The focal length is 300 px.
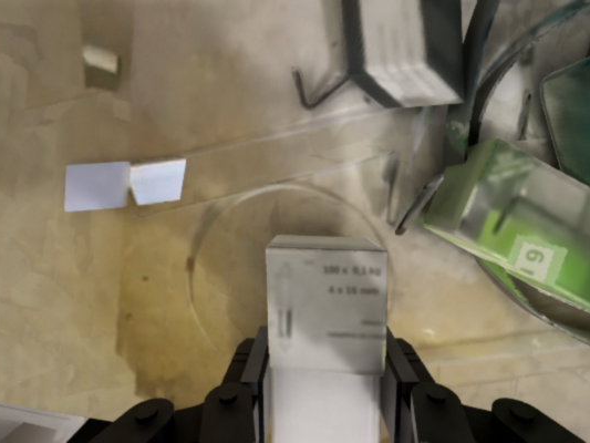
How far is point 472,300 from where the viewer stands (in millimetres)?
144

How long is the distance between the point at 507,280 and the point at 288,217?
0.099m

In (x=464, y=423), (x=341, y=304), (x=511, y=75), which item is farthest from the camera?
(x=511, y=75)

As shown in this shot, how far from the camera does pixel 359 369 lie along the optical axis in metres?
0.097

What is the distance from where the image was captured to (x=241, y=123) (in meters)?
0.140

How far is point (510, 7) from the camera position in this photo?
5.08 inches

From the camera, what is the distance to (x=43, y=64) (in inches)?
5.56

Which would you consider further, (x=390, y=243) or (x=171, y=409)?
(x=390, y=243)

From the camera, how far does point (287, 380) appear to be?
10.1 centimetres

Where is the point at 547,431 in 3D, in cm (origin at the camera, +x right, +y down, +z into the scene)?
(5.7, 4.7, 6.4)

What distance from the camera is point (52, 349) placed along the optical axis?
0.511 feet

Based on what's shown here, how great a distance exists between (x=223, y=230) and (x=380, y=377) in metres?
0.092

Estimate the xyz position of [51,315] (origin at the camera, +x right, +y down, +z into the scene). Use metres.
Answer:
(-0.122, 0.047, 0.154)

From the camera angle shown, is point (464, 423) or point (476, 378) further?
point (476, 378)

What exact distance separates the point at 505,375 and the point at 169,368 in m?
0.172

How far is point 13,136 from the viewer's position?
145 millimetres

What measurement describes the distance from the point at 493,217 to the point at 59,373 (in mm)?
213

